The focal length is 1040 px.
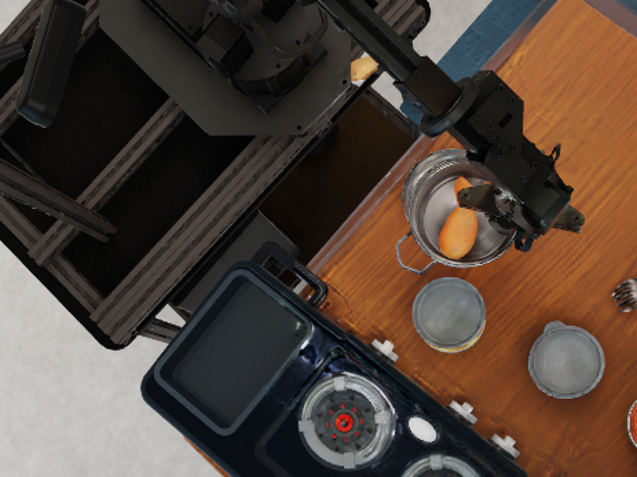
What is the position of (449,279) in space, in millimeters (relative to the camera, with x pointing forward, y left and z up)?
(971, -119, -38)

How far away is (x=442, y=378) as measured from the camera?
101.0cm

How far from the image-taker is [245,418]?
98.9 centimetres

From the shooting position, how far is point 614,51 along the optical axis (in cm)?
104.3

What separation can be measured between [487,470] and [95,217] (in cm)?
46.0

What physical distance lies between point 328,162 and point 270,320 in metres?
0.609

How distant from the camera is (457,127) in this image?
73.9 cm

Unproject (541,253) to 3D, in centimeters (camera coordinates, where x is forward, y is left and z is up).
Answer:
(101.8, -21.2, -1.5)

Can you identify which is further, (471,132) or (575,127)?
(575,127)

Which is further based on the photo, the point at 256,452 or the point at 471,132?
the point at 256,452

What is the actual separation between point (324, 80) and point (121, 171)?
0.231 meters

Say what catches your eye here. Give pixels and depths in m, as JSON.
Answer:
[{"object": "short can", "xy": [573, 364], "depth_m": 0.971}, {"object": "dark stove", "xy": [270, 345], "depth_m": 1.031}]

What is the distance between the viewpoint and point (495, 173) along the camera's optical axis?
0.746 meters

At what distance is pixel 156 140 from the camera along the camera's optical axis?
1.098m

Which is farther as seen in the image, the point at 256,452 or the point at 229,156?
the point at 229,156

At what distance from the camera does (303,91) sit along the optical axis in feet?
3.472

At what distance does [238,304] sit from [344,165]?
598 mm

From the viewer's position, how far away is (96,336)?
1105 mm
